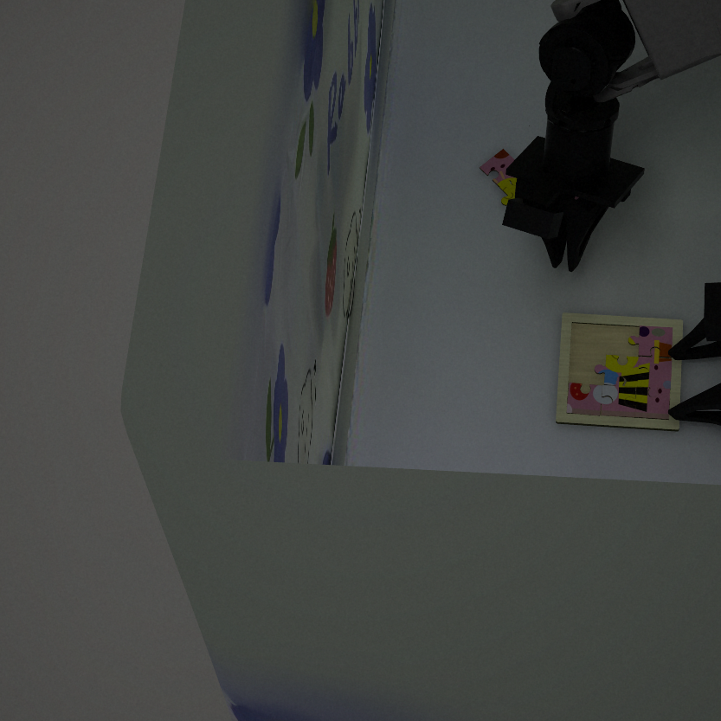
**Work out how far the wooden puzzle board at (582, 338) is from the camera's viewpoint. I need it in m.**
2.21 metres

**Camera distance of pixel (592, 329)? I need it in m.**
2.22 metres

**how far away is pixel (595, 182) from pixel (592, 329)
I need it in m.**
0.15 metres

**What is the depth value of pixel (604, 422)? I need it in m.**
2.17 metres

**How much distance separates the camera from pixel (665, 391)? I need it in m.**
2.18 metres

